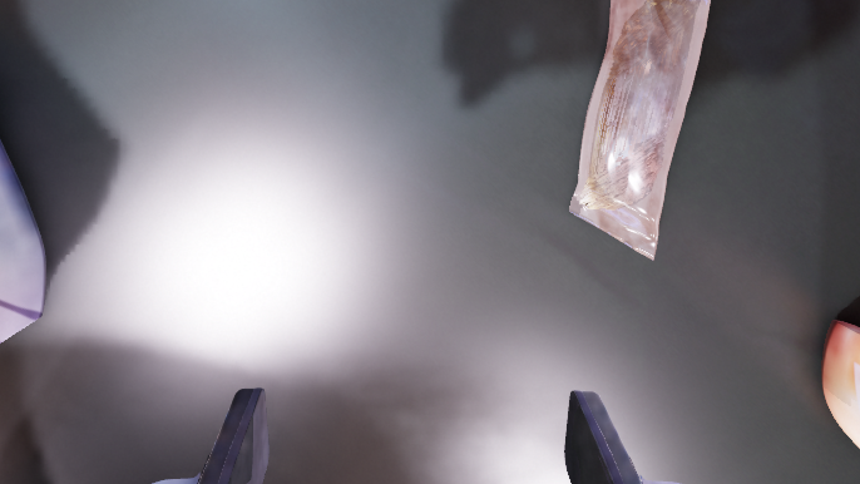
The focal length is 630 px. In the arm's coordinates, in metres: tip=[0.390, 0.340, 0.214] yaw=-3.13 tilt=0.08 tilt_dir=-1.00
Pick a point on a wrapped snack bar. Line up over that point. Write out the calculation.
Wrapped snack bar: pixel (651, 64)
Going straight down, the gripper lands at: (421, 225)
Gap right in the image ≈ 0.097 m
Gap up in the image ≈ 0.079 m
Image right, in the arm's axes = (cos(yaw), sin(yaw)) = (cos(-3.13), sin(-3.13)) = (-1.000, -0.012)
Image up, in the arm's axes = (-sin(yaw), cos(yaw)) = (0.012, -1.000)
Move = gap right · image right + gap up · image up = 0.097 · (-1.000, -0.012) + 0.079 · (0.012, -1.000) = (-0.096, -0.080) m
Goal = tip + move = (0.390, 0.340) + (-0.096, -0.080) = (0.294, 0.260) m
Length of the move = √((-0.096)² + (-0.080)²) = 0.125 m
Lined up to begin with (within 0.02 m)? 0.125 ≥ 0.02, so no
